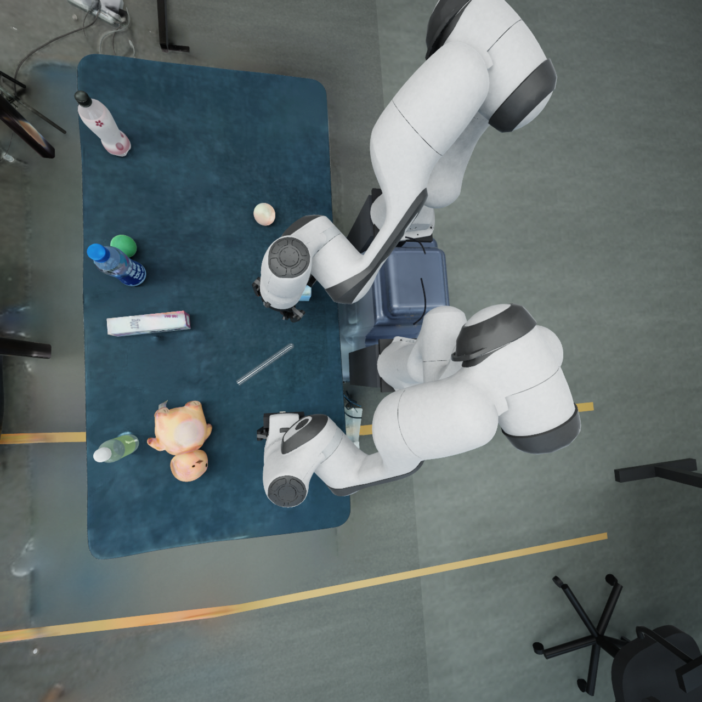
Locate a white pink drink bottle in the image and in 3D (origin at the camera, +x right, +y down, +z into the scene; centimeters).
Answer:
[96,116], at (-62.5, -57.5, 87.9)

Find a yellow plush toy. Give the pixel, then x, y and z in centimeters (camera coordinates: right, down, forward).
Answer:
(191, 428), at (-41.5, 20.1, 93.4)

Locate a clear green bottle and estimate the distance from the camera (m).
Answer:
(129, 445), 0.933 m

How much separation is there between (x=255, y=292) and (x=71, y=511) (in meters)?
1.519

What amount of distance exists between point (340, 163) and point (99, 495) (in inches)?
72.65

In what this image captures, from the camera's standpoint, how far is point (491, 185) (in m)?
2.156

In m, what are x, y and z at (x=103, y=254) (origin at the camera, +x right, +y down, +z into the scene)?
(-0.570, -0.222, 0.825)

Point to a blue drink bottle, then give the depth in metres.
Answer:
[130, 269], 0.928 metres

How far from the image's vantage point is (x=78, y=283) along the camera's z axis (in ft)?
5.448

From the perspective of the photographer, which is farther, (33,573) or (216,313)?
(33,573)

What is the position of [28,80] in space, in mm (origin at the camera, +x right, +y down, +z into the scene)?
(-1511, -1264, 1677)

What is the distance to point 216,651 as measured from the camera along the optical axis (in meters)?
1.672

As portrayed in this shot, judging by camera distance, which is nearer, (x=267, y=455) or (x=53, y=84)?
(x=267, y=455)

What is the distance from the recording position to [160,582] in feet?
5.395

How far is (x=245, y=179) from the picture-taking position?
3.647 ft

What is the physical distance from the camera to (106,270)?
0.870m

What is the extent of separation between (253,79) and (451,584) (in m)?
2.421

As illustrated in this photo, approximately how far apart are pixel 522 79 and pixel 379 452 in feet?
1.894

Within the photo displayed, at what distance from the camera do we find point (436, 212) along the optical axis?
6.782ft

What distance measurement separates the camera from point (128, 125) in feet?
3.449
